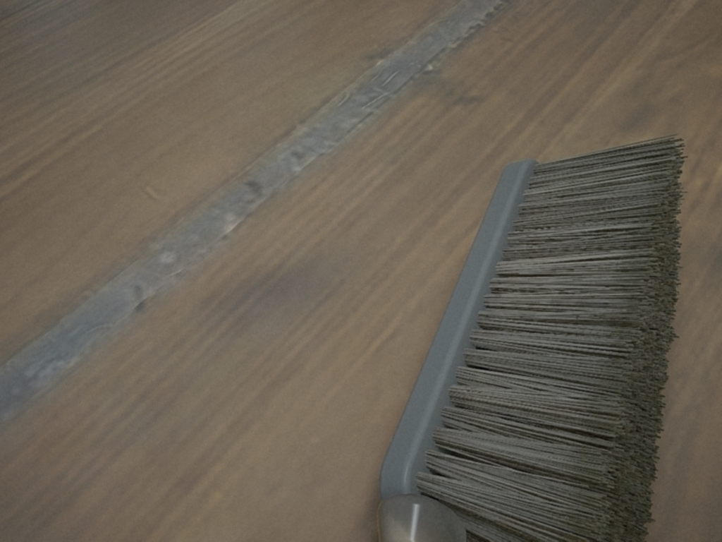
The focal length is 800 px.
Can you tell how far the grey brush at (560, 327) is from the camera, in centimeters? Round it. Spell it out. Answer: nineteen centimetres
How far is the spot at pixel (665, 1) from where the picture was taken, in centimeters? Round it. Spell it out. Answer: thirty-six centimetres
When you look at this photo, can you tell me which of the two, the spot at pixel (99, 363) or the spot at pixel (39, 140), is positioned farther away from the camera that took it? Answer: the spot at pixel (39, 140)
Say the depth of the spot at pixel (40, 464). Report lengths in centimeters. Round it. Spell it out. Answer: twenty-one centimetres
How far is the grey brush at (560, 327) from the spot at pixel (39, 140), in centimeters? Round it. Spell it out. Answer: twenty-two centimetres
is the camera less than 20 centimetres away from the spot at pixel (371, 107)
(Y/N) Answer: N
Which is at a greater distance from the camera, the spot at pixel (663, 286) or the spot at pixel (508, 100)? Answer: the spot at pixel (508, 100)
